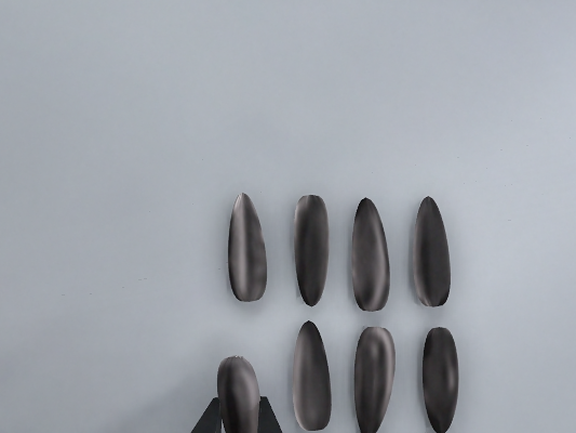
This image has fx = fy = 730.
> Depth to the point at (x=146, y=131), please. Give it in centimetres.
About 19.5cm.
> Please verify whether the lens is less than 7.9cm from the sunflower seed @ (x=309, y=394).
No.
> Give the 3D distance separating the sunflower seed @ (x=309, y=394) and the point at (x=459, y=312). Give it in centimetres.
About 4.6cm.
> camera to the point at (x=292, y=208) distance pls
Give it in centimetres.
About 19.5cm.
> How far is the point at (x=292, y=208) located from the point at (x=455, y=401)? Give it in centimetres.
About 6.6cm.
> The point at (x=135, y=92) is how far from the camera? Give it in centimetres.
About 19.6cm.
> From where this photo was taken, how far away is the point at (x=286, y=95)? Give it in centimetres.
About 19.6cm.
> Does the point at (x=447, y=343) fall at a range of less than 47cm from the camera?
Yes.
